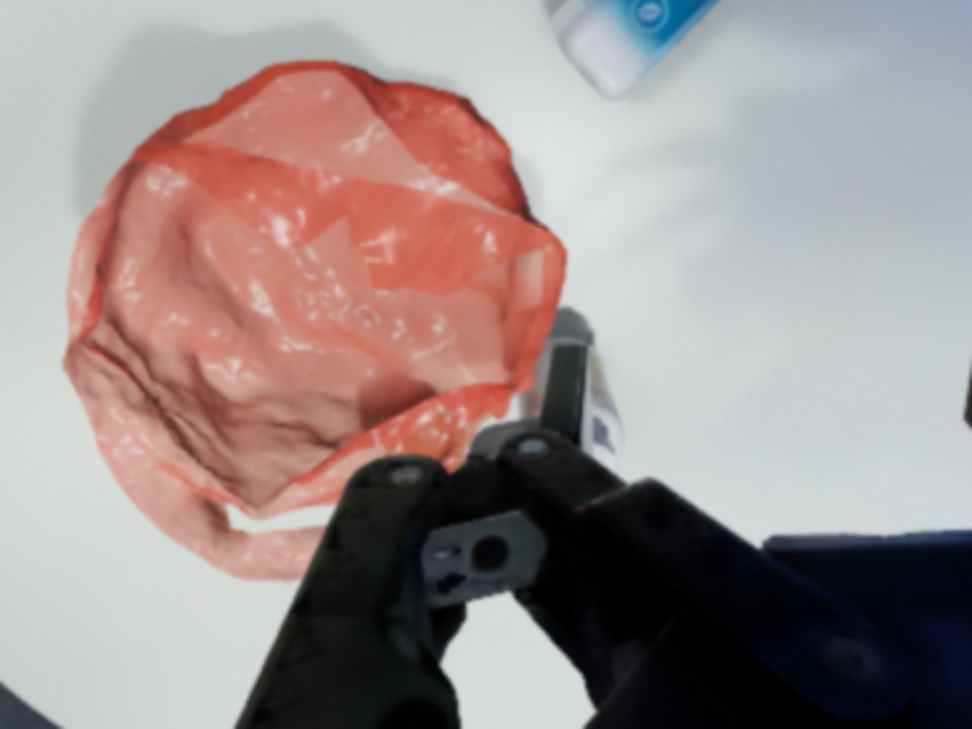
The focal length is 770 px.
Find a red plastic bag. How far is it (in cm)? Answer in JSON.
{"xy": [305, 295], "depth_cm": 42.2}
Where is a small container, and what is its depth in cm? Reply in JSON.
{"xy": [602, 25], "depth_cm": 32.2}
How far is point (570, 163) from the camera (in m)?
0.410
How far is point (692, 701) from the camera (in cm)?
7.5
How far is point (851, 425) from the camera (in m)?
0.535
